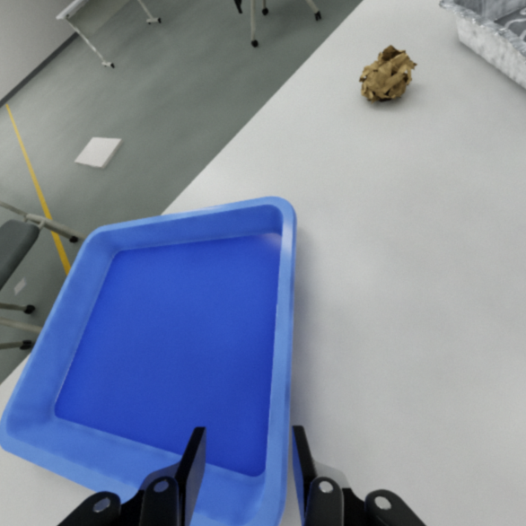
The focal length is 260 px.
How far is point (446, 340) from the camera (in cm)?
21.1
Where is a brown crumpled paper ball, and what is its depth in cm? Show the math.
Pixel: (388, 84)
Opposite edges: (373, 62), (402, 93)
Span in the image = √((402 − 373)² + (93 − 62)²) = 42 px
Real span ≈ 5.7 cm
Depth = focal length × real span ÷ span in the image = 260 × 5.7 ÷ 42 = 35.3 cm
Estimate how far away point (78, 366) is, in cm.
35.7
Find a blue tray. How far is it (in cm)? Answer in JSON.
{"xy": [170, 346], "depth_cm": 31.2}
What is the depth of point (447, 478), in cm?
17.6
